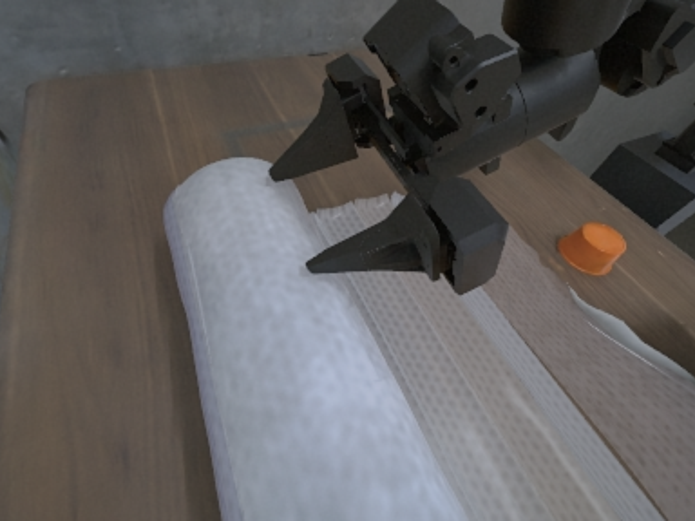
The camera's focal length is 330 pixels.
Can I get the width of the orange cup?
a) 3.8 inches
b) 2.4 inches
b
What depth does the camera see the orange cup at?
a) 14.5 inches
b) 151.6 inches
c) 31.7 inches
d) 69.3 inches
a
